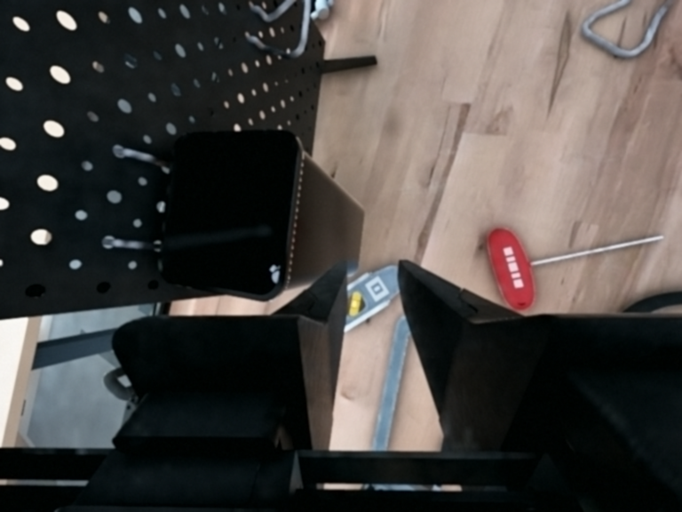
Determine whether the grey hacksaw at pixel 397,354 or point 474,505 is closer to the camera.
Point 474,505.
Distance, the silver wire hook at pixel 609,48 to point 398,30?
Around 20.4 cm.
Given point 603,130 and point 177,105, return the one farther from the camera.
Point 603,130.
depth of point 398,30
Around 30.4 cm.
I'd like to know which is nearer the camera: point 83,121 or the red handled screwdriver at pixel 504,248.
Point 83,121.
